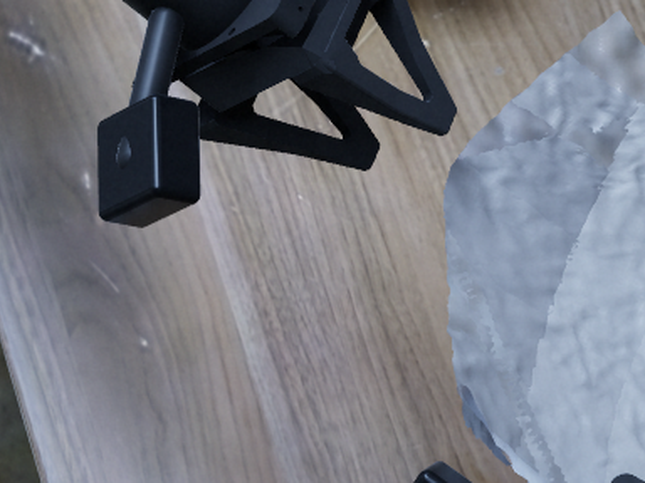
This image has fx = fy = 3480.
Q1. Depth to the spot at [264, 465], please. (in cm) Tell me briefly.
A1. About 162 centimeters from the camera.

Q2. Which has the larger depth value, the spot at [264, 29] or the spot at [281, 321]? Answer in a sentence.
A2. I think the spot at [281, 321].

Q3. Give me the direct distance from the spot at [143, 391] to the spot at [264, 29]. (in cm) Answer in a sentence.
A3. That's roughly 34 centimeters.

